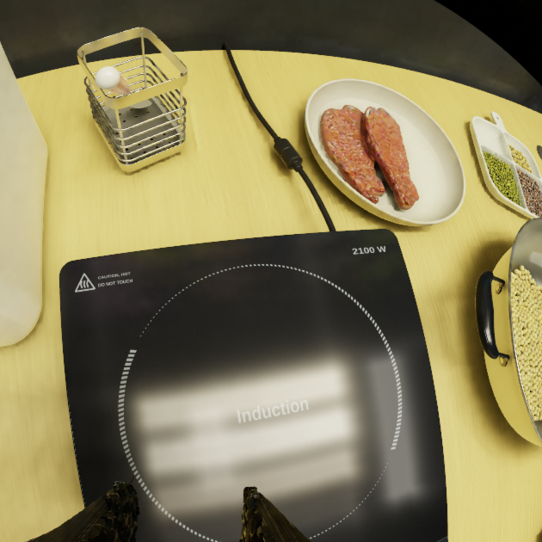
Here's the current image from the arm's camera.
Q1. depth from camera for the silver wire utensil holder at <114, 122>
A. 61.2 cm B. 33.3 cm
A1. B.

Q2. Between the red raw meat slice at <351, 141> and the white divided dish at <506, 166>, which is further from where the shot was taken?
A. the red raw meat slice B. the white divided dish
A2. B.

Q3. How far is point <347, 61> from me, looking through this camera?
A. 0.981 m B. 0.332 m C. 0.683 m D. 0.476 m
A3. D.

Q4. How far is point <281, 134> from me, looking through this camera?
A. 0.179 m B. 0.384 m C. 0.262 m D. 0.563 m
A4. B.

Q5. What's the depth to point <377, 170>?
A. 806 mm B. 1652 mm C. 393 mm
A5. C.

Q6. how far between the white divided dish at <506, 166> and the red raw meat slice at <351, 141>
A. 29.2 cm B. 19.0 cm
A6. A.

